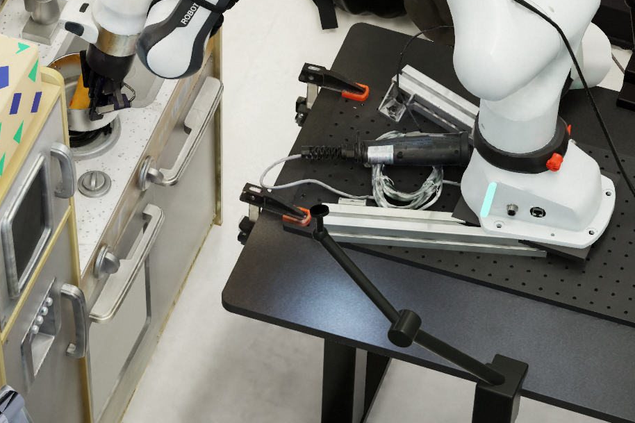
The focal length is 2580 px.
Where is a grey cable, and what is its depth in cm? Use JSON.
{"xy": [383, 185], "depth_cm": 379.4}
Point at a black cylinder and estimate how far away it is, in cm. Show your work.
Position in the image: (443, 144)
Opposite edges: (362, 148), (468, 148)
Apparent span = 468 - 362 = 106 px
Real span ≈ 15.8 cm
Depth = focal length · real span / apparent span = 2580 · 15.8 / 106 = 384.6 cm
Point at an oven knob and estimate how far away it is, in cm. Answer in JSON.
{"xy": [107, 260], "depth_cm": 397.3}
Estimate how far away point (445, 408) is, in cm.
444.2
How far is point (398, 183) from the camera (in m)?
3.832
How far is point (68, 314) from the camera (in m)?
3.912
